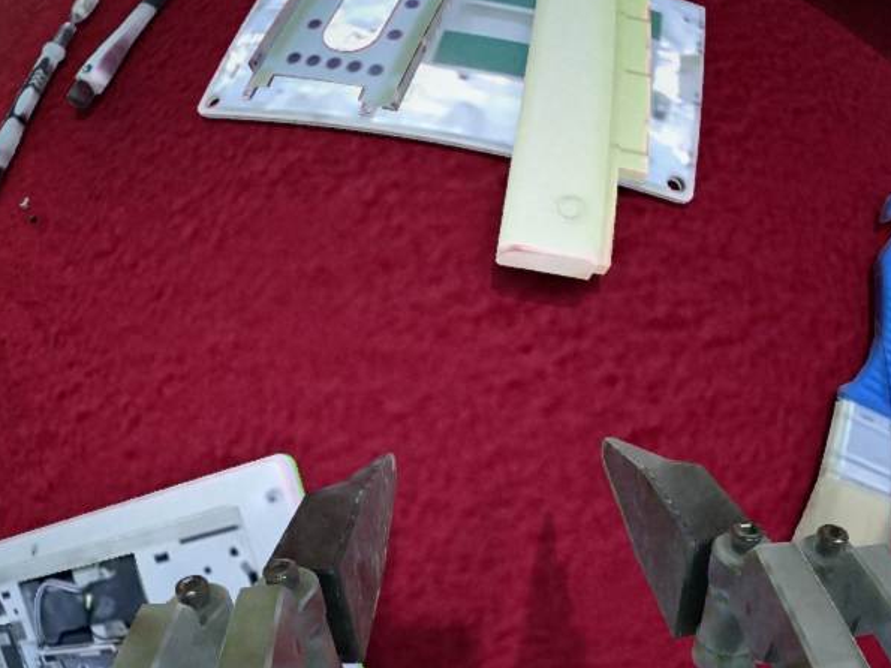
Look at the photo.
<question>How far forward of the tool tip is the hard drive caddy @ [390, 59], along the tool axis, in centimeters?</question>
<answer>10.6 centimeters</answer>
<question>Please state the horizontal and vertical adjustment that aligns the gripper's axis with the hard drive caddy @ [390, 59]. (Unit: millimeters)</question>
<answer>left by 41 millimeters, up by 132 millimeters</answer>
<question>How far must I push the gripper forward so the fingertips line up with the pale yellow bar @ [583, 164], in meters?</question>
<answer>0.064 meters</answer>
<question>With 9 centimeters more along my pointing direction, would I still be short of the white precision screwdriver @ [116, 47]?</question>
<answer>yes</answer>
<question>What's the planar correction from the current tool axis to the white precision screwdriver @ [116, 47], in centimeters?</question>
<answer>left by 18.8 centimeters, up by 16.8 centimeters</answer>
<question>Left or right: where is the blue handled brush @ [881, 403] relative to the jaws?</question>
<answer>right</answer>
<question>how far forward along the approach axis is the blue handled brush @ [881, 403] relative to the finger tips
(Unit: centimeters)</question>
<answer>4.4 centimeters</answer>
